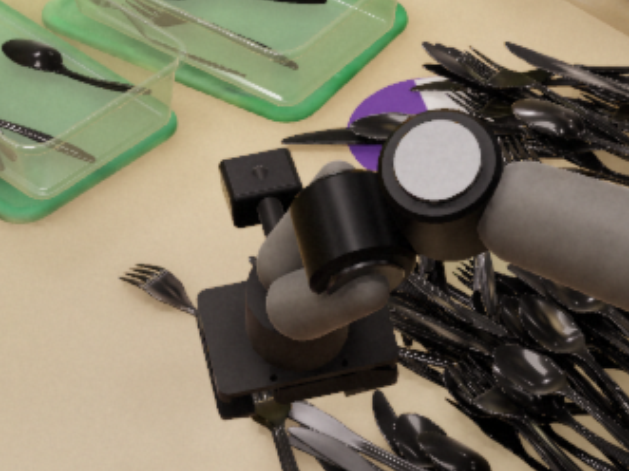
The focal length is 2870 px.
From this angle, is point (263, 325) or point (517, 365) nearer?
point (263, 325)

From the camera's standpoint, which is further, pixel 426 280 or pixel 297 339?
pixel 426 280

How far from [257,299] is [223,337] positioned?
0.160 ft

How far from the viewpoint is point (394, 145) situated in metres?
1.46

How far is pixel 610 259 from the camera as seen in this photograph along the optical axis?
4.642ft

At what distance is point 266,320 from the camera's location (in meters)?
1.54

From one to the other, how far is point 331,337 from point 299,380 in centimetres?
3.9

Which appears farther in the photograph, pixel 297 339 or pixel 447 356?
pixel 447 356

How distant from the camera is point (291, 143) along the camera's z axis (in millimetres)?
1953

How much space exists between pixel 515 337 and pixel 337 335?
0.780 feet

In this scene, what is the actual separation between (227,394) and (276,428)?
173 millimetres

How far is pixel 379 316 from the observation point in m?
1.59

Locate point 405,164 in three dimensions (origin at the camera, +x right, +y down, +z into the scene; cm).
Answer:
(4.6, -3.6, 144.8)

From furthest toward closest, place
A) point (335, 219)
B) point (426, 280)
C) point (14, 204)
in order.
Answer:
point (14, 204) → point (426, 280) → point (335, 219)

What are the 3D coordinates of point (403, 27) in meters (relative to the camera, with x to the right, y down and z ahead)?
(0.064, -0.148, 2.051)

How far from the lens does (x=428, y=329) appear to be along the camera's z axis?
1.76 meters

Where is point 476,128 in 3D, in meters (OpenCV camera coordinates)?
(0.082, -0.054, 1.453)

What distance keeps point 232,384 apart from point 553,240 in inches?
9.07

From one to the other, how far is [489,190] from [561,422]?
0.32 meters

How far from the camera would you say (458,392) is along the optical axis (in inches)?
68.68

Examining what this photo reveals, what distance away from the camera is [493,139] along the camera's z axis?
1.45 m

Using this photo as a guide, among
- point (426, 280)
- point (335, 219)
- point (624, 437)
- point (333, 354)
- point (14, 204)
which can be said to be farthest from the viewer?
point (14, 204)

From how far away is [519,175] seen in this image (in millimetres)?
1442
